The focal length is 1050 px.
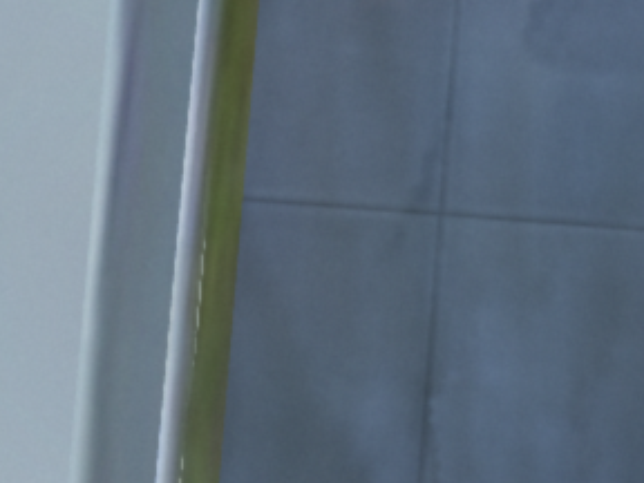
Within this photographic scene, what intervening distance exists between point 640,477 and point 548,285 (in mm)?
50

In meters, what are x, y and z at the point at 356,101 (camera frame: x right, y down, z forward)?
(0.009, -0.035, 0.261)

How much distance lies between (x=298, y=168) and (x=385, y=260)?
3.1cm

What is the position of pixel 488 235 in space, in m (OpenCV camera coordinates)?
(0.041, -0.001, 0.257)

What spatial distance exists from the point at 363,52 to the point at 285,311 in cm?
6.7

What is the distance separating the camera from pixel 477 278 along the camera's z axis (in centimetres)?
25.7

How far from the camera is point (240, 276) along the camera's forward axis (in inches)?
10.34

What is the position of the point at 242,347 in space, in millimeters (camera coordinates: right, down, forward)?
(-20, 26, 262)

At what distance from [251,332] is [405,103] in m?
0.068

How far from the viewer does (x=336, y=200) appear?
0.261m

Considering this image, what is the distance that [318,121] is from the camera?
261mm

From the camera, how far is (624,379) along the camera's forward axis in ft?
0.828

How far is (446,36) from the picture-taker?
259 millimetres

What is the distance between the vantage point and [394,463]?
258 mm

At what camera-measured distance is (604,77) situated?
0.835ft

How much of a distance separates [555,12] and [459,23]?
0.077 feet

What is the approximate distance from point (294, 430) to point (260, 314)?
3.0cm

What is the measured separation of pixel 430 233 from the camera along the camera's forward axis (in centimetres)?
25.8
